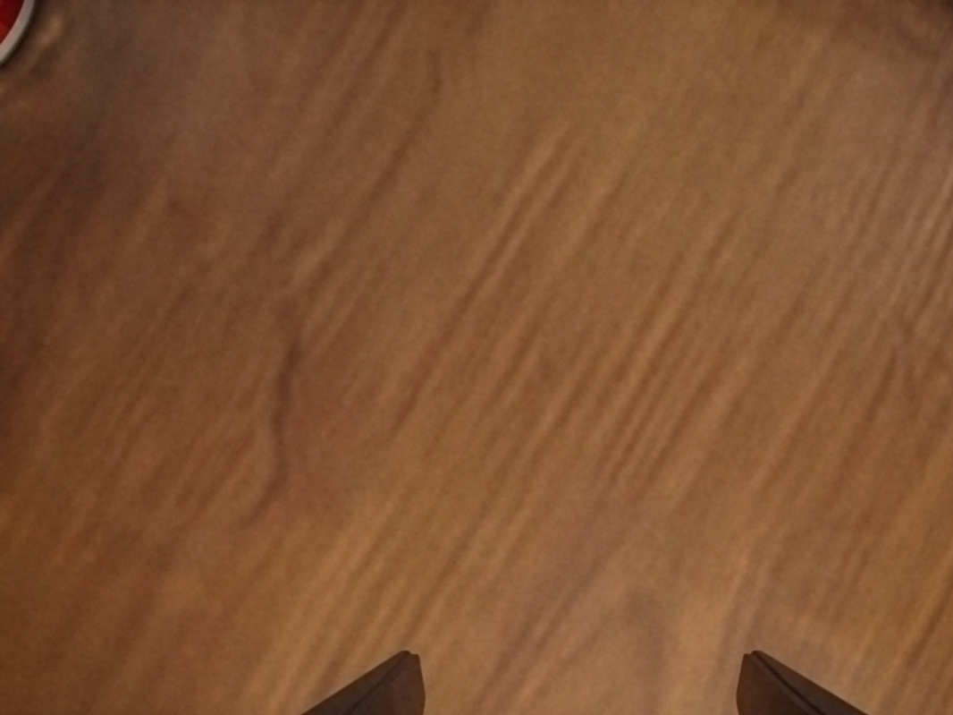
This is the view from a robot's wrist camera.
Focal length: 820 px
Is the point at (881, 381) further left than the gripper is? no
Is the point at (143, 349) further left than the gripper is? yes
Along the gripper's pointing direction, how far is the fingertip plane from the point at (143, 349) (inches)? Estimated 2.8 in.
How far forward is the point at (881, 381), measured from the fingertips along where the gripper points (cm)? The point at (881, 381): 8.0 cm.
